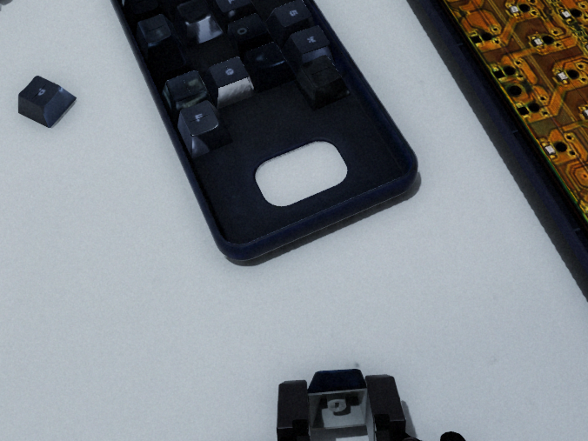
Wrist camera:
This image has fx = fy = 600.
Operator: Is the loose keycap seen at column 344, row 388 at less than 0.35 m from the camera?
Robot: yes
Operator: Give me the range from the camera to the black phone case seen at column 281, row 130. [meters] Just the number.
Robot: 0.244
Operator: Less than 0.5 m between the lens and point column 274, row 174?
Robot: yes
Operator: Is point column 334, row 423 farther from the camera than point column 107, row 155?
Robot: no
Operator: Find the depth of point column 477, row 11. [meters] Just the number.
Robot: 0.244
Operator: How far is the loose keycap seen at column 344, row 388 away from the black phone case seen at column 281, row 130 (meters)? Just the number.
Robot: 0.114
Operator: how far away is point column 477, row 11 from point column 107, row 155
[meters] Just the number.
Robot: 0.163
